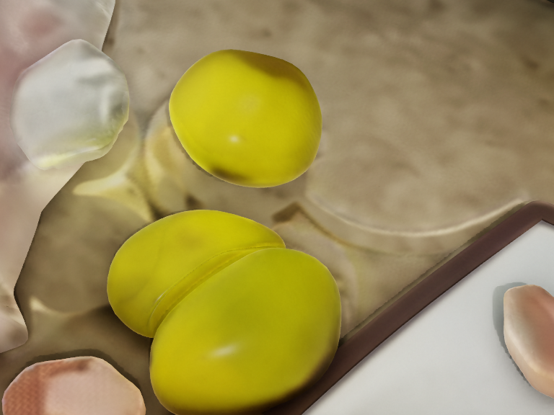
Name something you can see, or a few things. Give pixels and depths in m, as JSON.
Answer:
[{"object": "yellow-green fruit", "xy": [221, 352], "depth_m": 0.443}, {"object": "yellow fruit", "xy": [243, 112], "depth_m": 0.492}]

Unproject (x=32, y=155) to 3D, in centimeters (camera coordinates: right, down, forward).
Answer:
(-7.3, -1.6, 49.9)

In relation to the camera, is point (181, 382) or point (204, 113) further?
point (204, 113)

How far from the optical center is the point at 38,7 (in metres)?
0.533

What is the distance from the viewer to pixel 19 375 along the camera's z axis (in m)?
0.451

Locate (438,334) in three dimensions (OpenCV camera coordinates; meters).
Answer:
(0.046, 0.036, 0.474)

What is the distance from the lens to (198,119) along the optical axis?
1.620 ft

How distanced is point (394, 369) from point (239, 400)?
0.046 metres

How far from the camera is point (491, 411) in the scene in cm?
45.5

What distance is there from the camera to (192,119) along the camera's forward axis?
1.626 ft

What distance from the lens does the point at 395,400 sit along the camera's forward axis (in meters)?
0.457

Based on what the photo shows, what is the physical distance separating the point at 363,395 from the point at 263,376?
3.0cm

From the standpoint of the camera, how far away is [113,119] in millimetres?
498

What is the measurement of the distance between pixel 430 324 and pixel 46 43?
15.2 cm

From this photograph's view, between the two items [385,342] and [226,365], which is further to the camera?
[385,342]

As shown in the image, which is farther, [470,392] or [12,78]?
[12,78]

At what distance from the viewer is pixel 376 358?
468 millimetres
